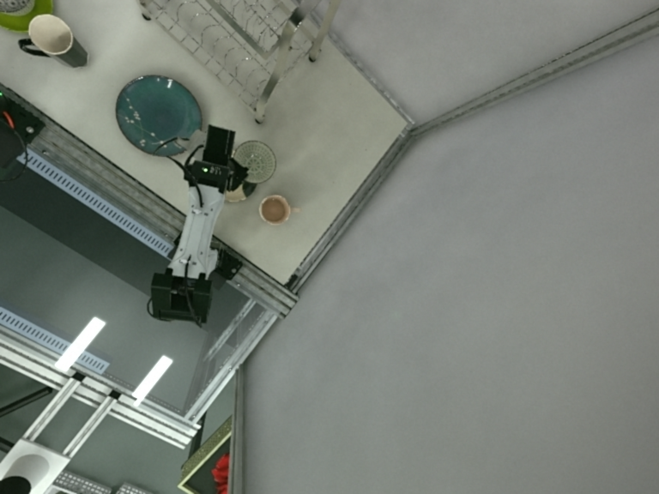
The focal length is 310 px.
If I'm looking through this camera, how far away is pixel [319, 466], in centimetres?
46.0

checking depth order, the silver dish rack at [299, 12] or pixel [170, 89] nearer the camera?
silver dish rack at [299, 12]

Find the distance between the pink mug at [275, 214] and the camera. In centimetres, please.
98.0

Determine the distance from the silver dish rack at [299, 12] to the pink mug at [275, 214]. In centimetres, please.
54.9

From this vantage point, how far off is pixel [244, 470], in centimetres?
61.1

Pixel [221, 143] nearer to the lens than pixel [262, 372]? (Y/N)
Y

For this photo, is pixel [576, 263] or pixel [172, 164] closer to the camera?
pixel [576, 263]

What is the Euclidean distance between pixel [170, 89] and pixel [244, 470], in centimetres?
95.4

